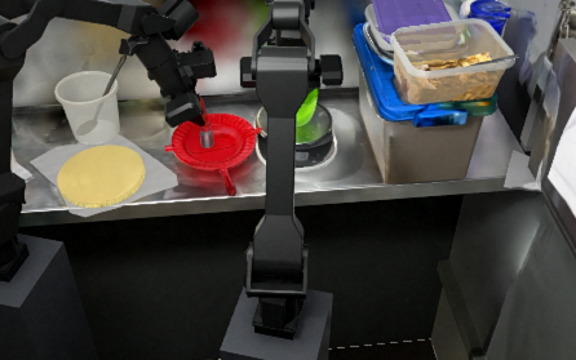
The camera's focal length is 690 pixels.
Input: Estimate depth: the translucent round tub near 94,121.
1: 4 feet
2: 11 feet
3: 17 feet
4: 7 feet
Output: 1
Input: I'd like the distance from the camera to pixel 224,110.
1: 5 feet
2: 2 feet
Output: 1
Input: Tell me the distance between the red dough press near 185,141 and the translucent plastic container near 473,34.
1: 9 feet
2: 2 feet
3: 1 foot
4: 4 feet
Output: 2
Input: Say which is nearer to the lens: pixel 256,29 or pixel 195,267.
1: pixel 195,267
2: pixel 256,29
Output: 2
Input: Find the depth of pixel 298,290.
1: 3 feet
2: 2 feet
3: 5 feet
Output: 1
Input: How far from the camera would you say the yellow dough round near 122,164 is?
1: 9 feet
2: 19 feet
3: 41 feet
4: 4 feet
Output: 4
